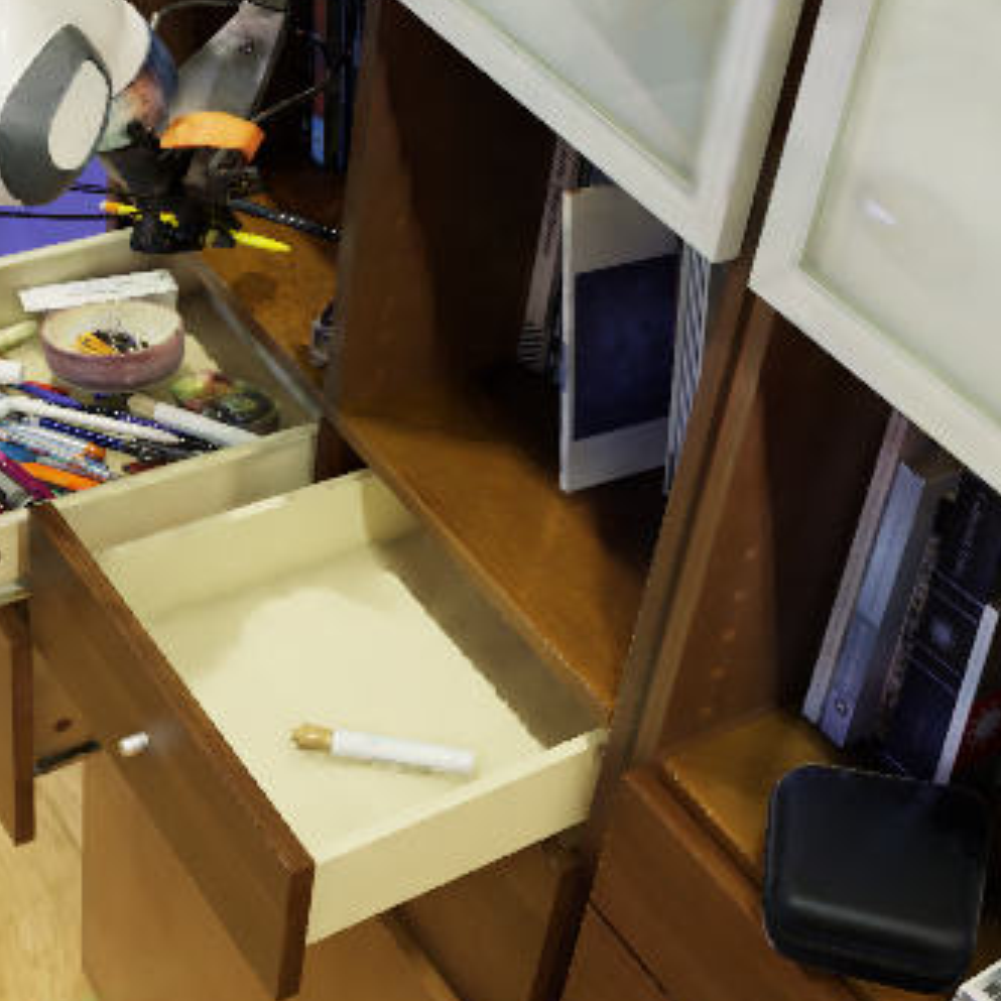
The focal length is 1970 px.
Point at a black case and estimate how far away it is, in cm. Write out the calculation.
Location: (905, 863)
Edges: (765, 861), (982, 897)
Size in pixels = √((982 − 765)² + (897 − 861)²) = 220 px
True size ≈ 12.1 cm
Depth = focal length × true size ÷ size in pixels = 1970 × 12.1 ÷ 220 = 108.3 cm
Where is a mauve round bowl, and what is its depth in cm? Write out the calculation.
Location: (55, 343)
Edges: (43, 346), (183, 346)
Size in pixels = 183 − 43 = 140 px
True size ≈ 10.7 cm
Depth = focal length × true size ÷ size in pixels = 1970 × 10.7 ÷ 140 = 150.6 cm
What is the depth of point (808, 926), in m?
1.06
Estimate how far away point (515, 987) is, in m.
1.38
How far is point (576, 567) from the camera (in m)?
1.31
